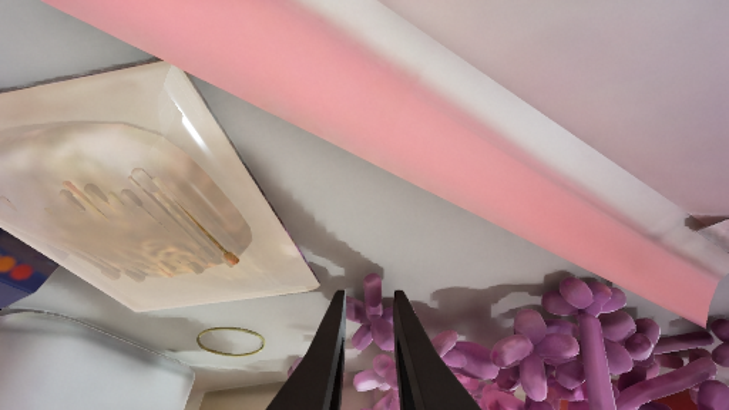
What distance separates pixel (178, 16) from the camera? 1.7 inches
From the camera's viewpoint, is pixel (12, 383) closer in than pixel (437, 71)? (yes/no) no
Pixel (380, 392) — depth? 8.0 inches
Between pixel (437, 71) and pixel (628, 244), what's the distance? 3.1 inches
Give me the depth of pixel (672, 284). 3.8 inches
